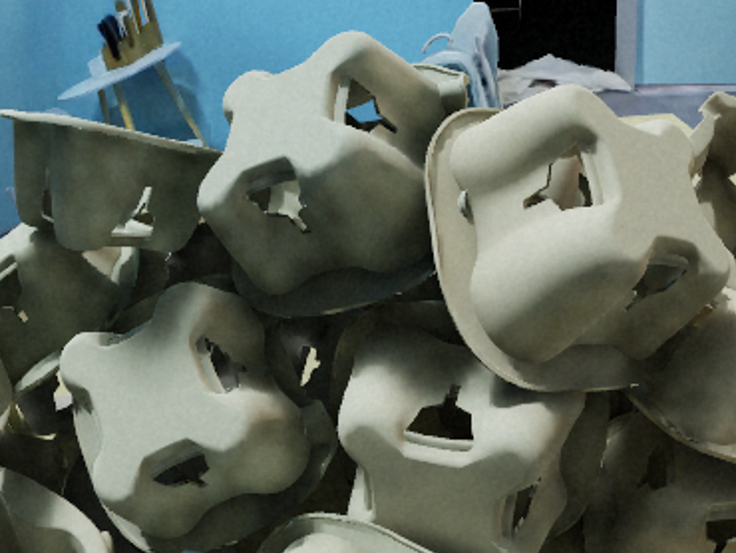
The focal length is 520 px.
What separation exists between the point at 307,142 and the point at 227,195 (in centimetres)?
3.3

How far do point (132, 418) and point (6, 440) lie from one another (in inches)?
5.28

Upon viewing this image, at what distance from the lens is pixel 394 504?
155mm

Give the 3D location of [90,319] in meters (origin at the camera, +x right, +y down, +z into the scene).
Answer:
(-0.124, 0.016, 0.210)

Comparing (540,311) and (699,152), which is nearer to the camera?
(540,311)

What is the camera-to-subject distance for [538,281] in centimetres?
13.2

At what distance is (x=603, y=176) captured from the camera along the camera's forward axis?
13.1cm

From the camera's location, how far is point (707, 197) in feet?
0.859

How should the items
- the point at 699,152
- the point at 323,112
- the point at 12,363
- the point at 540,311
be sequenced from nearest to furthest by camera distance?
the point at 540,311 < the point at 323,112 < the point at 12,363 < the point at 699,152

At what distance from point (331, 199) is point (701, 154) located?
0.658 ft

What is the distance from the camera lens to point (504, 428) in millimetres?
139

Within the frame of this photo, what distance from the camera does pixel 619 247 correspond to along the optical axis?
118mm

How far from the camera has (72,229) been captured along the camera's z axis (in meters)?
0.173

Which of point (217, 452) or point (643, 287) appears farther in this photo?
point (643, 287)

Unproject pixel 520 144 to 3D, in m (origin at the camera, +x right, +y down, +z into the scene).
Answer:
(0.043, -0.039, 0.145)

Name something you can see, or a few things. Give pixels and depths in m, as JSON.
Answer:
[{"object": "beige pulp cup carrier", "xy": [536, 275], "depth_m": 0.132}, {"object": "moulded pulp packaging", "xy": [48, 532], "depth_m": 0.158}]

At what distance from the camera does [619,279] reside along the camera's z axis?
0.119 m

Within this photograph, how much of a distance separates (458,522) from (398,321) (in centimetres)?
7.4
